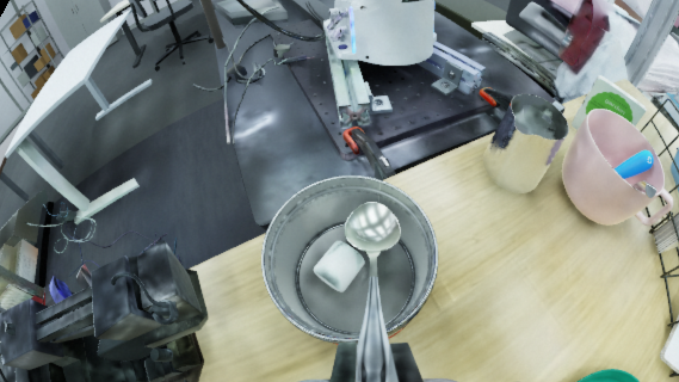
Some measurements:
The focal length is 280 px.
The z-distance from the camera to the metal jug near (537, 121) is 28 centimeters.
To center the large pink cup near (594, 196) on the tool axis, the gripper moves 24 centimeters to the right and 8 centimeters up.
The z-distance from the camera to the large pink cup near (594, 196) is 23 centimeters.
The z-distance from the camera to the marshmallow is 20 centimeters.
